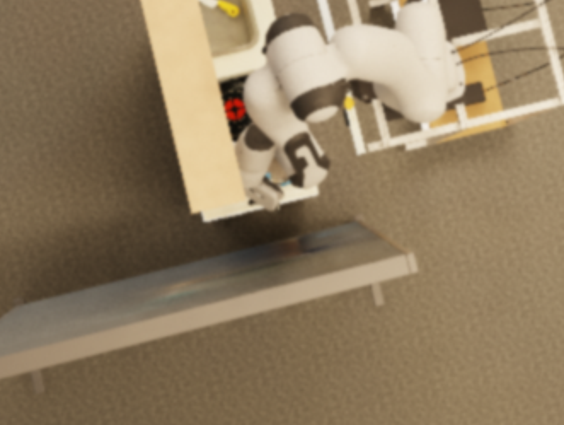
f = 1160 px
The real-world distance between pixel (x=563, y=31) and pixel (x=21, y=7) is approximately 1.64 meters.
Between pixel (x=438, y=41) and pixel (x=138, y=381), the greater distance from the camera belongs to pixel (x=138, y=381).
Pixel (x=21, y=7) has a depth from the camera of 3.45 meters.
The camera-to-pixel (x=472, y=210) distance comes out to 3.48 meters.
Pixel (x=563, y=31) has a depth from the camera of 3.49 meters.
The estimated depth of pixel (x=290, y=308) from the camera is 3.46 meters.
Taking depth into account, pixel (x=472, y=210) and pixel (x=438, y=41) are 1.17 meters apart.
